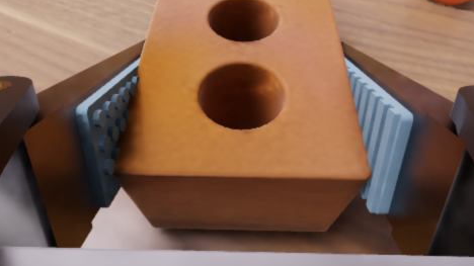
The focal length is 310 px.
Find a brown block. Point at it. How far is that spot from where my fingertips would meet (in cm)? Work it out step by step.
Where the fingertips would meet: pixel (244, 72), depth ~ 11.2 cm
Brown block: pixel (265, 104), depth ~ 9.0 cm
Ahead = object depth - fingertip depth = 9.0 - 11.2 = -2.2 cm
Right of the fingertips ~ 0.6 cm
Down from the fingertips ~ 1.3 cm
Straight-line distance = sqrt(ahead**2 + right**2 + down**2) = sqrt((-2.2)**2 + 0.6**2 + 1.3**2) = 2.6 cm
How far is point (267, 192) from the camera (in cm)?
6.9
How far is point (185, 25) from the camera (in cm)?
8.8
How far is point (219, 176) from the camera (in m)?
0.062
